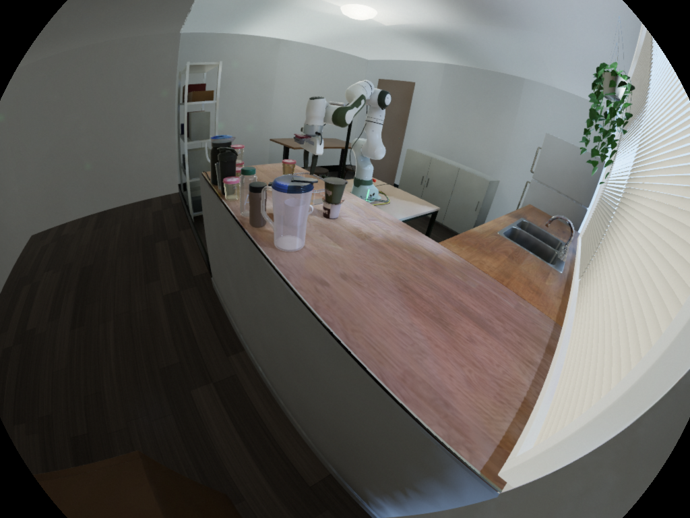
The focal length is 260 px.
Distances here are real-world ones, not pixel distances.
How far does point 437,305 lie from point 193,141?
2729 mm

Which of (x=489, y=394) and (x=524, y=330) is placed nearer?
(x=489, y=394)

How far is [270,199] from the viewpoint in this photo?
116.4cm

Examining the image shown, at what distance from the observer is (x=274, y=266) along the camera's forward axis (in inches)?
29.36

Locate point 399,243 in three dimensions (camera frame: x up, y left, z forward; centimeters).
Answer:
(5.8, -20.6, 97.8)

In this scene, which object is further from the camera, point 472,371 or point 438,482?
point 472,371

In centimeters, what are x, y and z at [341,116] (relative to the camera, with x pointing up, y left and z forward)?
(62.0, 1.3, 102.4)

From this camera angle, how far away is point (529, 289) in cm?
84.7

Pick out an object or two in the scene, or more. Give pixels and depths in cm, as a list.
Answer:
- pitcher (290,234): 78.6 cm
- green cup (335,184): 96.2 cm

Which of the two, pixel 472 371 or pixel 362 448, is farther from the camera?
pixel 362 448

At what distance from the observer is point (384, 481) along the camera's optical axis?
0.58 meters

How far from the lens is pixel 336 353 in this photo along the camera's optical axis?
1.835 ft

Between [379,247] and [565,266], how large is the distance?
1.13 metres

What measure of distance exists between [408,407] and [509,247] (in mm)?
1062

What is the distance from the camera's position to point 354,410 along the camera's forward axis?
57.6 cm

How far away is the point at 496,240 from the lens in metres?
1.19

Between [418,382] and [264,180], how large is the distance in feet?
4.23

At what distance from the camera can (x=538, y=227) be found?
157.2cm
